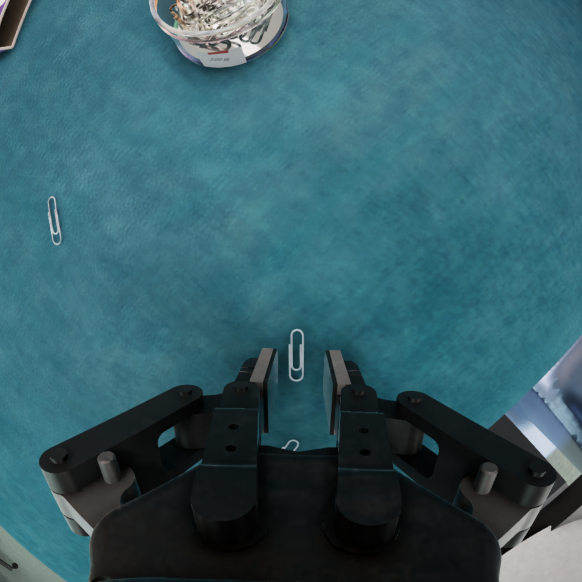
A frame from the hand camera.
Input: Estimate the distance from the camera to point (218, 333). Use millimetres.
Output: 163 millimetres
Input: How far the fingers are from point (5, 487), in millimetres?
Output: 333 millimetres
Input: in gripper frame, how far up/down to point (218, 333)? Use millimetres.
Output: Up: 13 millimetres
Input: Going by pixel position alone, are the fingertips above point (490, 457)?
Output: Yes
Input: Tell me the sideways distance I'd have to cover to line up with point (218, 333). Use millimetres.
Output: Left: 41 millimetres
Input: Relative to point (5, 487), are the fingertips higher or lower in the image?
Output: Higher
